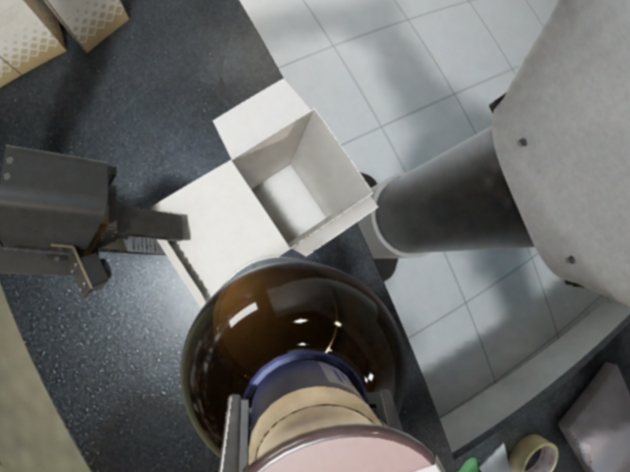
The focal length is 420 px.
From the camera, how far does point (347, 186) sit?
0.462 metres

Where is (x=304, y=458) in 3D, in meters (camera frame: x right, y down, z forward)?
(-0.001, 0.036, 0.062)

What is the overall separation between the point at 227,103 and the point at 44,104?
1.072ft

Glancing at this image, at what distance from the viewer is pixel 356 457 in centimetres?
6.3

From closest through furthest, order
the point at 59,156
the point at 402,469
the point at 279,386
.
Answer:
the point at 402,469, the point at 279,386, the point at 59,156

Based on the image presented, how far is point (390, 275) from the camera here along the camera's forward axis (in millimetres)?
1657

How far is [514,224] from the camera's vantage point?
41.3 cm

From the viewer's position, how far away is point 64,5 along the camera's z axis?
0.468 meters

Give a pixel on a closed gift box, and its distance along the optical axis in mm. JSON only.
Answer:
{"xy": [96, 7], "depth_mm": 528}

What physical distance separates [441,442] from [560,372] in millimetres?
1239

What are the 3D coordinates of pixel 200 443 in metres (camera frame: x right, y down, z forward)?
(-0.178, 0.339, 0.601)

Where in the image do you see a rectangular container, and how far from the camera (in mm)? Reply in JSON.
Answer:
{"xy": [596, 445], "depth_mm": 679}

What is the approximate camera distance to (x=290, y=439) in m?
0.064

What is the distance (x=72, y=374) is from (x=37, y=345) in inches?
3.16

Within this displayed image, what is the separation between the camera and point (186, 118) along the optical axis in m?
0.627

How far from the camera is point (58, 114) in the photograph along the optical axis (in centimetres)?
59.3

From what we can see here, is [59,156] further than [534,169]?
No

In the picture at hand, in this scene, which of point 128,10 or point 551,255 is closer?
point 551,255

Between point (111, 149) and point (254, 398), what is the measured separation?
1.991 feet
